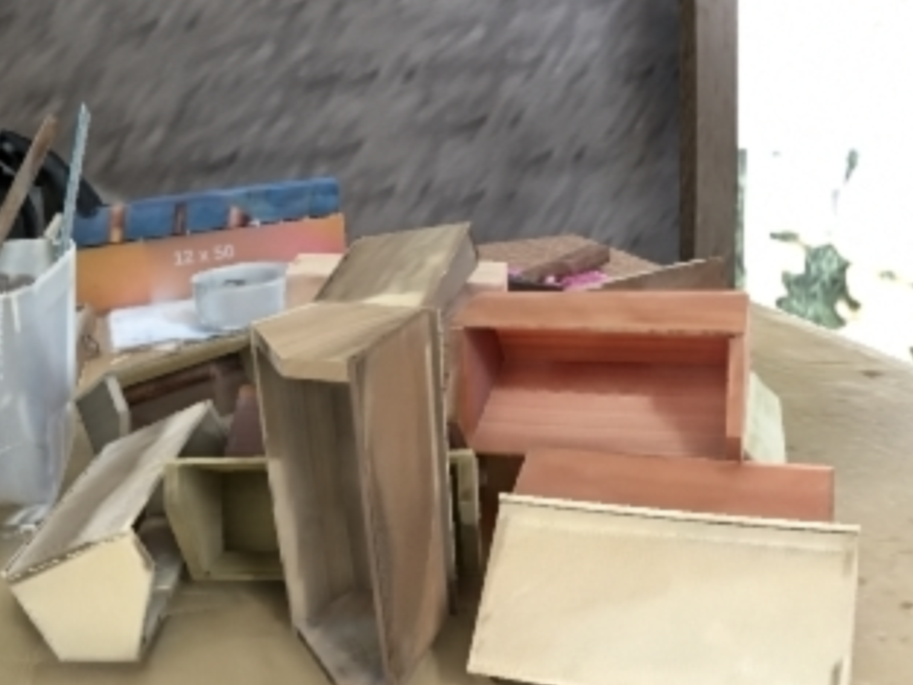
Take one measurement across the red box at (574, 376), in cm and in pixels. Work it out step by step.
Real size ≈ 12.2 cm
Edge pixels: (449, 376), (748, 376)
Size in the image = 748 - 449 = 299 px
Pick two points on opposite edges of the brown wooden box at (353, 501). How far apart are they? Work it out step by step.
Real size ≈ 6.2 cm
Edge pixels: (274, 509), (448, 492)
Size in the image = √((448 - 274)² + (509 - 492)²) = 175 px
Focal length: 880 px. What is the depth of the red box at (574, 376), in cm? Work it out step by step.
Depth = focal length × real size / size in the image = 880 × 12.2 / 299 = 35.9 cm
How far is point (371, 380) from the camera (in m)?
0.25
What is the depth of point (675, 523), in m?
0.28
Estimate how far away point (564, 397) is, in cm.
38.9
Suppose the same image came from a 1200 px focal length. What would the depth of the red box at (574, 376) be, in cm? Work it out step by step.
Depth = focal length × real size / size in the image = 1200 × 12.2 / 299 = 49.0 cm
